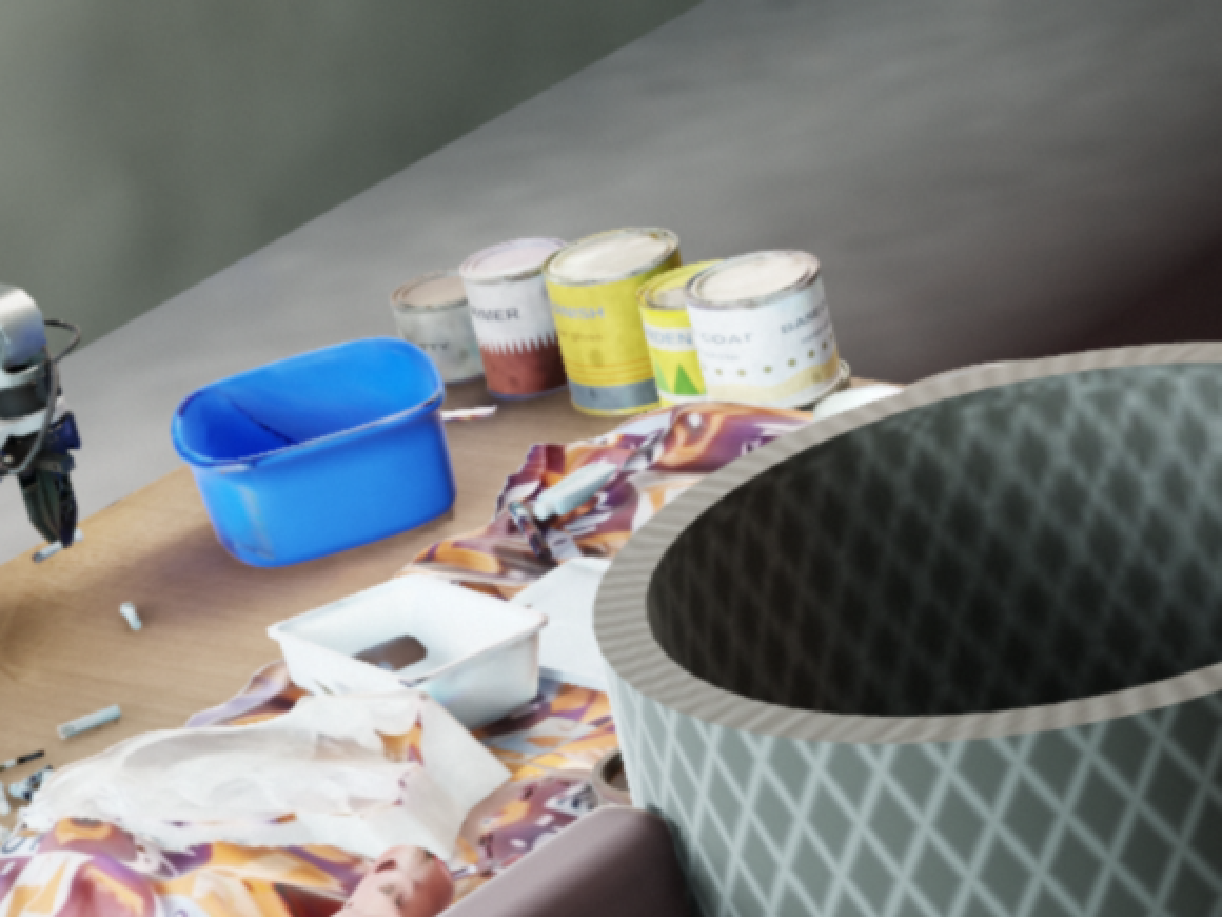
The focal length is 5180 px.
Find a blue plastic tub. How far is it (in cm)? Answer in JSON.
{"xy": [296, 456], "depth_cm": 386.4}
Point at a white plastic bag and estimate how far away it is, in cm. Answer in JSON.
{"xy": [203, 787], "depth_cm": 347.0}
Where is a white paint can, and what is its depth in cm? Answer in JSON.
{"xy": [736, 369], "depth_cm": 385.5}
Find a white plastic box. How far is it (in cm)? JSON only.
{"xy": [498, 675], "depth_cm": 354.4}
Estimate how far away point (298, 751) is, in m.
3.510
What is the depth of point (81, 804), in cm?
348.1
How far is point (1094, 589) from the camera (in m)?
3.087
